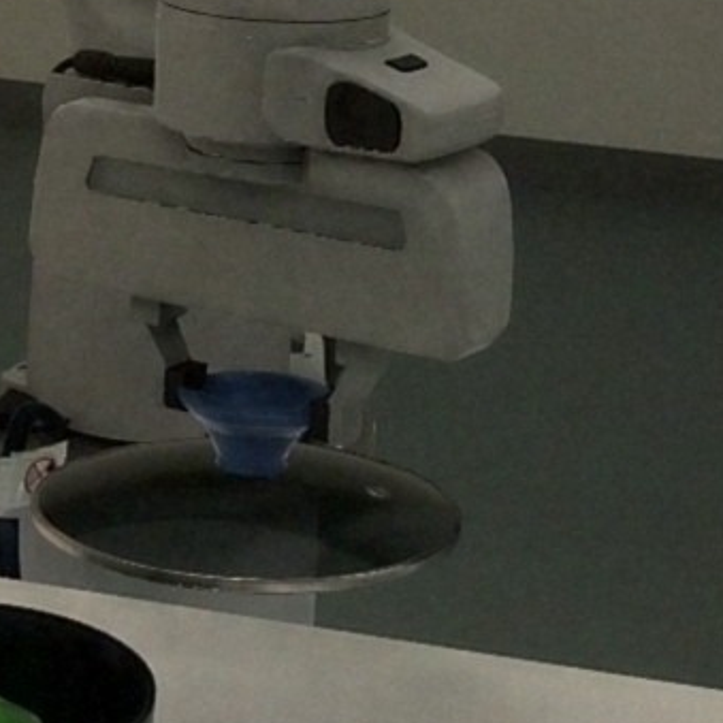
- Find the depth of the surface at column 143, row 169. No need to be exact.
- roughly 115 cm
- Along the viewing direction, how far away is the surface at column 587, row 681? No need to be exact.
- roughly 133 cm
- From where this photo was taken, how far away is the surface at column 512, row 668? No need to be exact.
- roughly 134 cm
